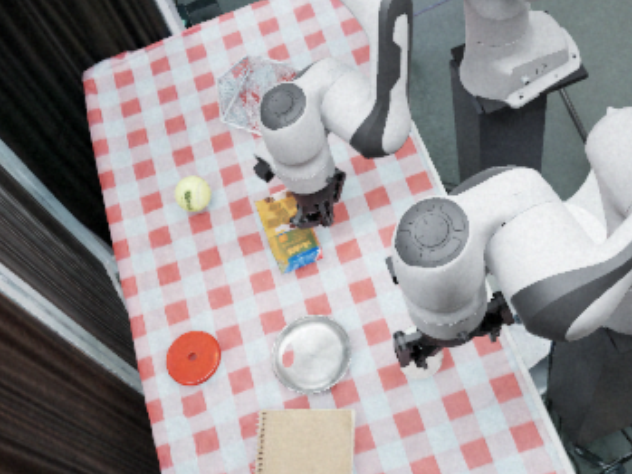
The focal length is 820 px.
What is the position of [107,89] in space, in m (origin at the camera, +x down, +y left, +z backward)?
(-0.311, 0.438, -1.731)

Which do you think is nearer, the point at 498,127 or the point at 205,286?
the point at 205,286

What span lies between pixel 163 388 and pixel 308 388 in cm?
25.4

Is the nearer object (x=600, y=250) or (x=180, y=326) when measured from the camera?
(x=600, y=250)

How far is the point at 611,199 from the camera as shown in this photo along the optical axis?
105.3 centimetres

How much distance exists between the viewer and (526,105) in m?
1.560

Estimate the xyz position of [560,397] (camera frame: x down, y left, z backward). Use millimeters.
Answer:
(358, -546, -1834)

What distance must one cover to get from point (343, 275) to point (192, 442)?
0.375 meters

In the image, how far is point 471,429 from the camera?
4.181ft

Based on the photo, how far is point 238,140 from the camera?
1611 mm

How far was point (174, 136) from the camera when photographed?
164.7 centimetres

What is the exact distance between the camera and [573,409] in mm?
1751

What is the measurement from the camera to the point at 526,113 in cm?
158.2

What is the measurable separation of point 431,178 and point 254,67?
1.504 ft

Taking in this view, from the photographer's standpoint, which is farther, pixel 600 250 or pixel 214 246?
pixel 214 246

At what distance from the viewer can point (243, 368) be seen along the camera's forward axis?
1.398m

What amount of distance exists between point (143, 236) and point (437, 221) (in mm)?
917
